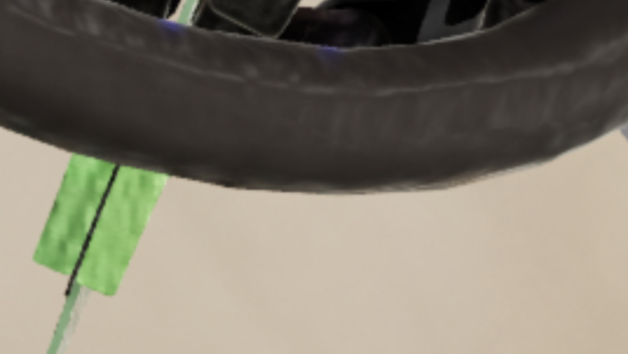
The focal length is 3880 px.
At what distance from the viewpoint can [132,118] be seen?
0.450 m

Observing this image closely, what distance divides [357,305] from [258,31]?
0.420 meters

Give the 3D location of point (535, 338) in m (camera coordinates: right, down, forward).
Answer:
(0.059, 0.043, 1.041)

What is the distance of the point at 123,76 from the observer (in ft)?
1.470

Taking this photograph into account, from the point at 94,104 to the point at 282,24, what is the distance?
13.0 cm

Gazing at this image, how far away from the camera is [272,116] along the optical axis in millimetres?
457

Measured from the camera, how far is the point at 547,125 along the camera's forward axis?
47.5cm

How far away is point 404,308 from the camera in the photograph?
3.304 ft

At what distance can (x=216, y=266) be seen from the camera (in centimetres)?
96.2

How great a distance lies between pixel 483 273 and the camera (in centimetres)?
103.7

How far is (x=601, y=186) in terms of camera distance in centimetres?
109.3

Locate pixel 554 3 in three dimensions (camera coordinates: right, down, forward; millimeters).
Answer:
(30, -21, 481)

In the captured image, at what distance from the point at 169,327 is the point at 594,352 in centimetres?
16.1

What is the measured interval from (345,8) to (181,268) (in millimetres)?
354

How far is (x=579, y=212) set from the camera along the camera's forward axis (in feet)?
3.544

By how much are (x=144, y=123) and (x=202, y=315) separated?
0.501 meters

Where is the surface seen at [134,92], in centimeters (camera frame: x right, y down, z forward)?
(-2.1, -1.0, 44.9)

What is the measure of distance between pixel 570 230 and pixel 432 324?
7.7cm
